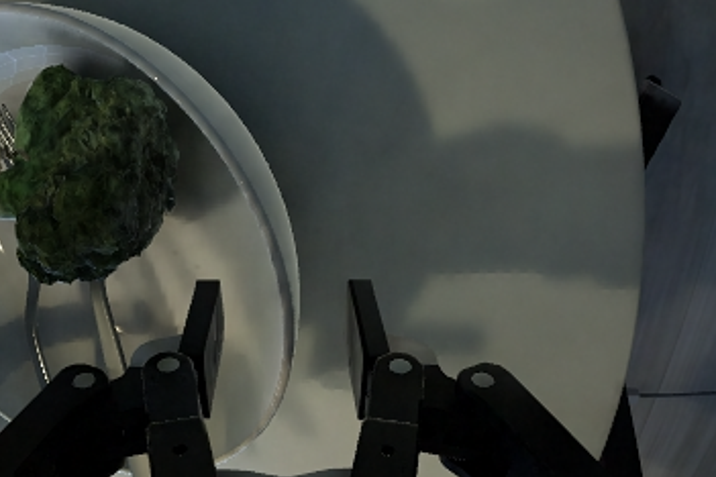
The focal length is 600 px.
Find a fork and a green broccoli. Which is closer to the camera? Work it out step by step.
Fork: at (33, 345), depth ≈ 21.0 cm
Green broccoli: at (96, 170), depth ≈ 15.6 cm
Compare the depths: 15.6 < 21.0
Closer: green broccoli
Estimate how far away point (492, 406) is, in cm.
11.8
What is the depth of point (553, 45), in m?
0.153
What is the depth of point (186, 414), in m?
0.117
